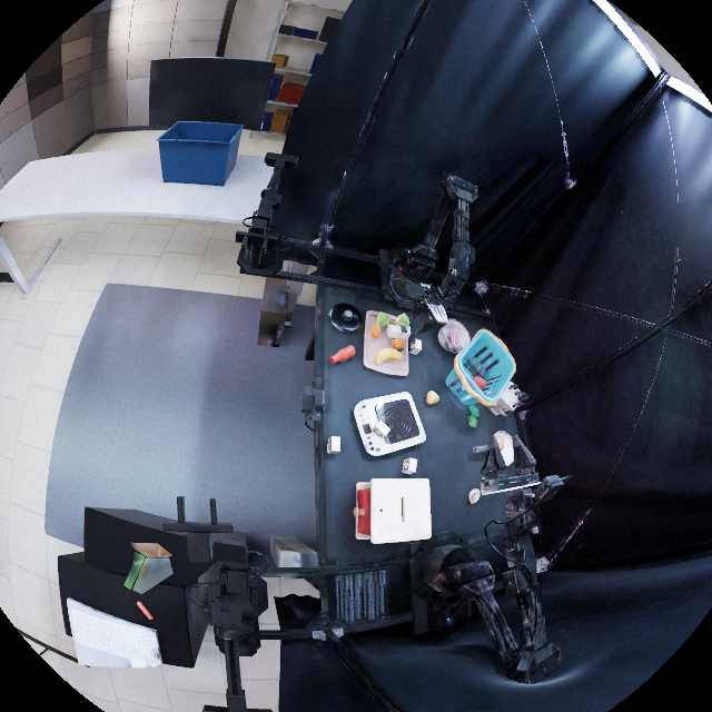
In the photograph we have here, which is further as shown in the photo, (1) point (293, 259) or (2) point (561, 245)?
(1) point (293, 259)

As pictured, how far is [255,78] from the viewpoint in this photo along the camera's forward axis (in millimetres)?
894

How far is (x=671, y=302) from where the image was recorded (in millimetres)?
473

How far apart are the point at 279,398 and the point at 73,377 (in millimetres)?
1223

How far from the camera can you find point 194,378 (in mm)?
1413

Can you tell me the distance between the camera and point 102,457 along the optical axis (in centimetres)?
104.3

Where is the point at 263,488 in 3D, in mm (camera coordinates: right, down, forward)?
(-440, 630, 1283)

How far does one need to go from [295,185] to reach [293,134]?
0.194m

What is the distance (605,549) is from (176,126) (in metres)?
2.325

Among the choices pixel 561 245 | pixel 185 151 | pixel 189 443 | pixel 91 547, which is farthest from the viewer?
pixel 189 443

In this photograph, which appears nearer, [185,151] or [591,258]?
[591,258]

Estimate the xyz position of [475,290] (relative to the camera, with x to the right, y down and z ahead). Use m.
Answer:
(0.549, -0.298, 1.282)

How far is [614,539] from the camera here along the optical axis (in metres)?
0.519

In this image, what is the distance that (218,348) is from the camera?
1.538 m

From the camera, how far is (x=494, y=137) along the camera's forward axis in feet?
2.216

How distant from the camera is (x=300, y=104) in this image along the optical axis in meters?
0.635

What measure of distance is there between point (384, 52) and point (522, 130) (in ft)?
1.542
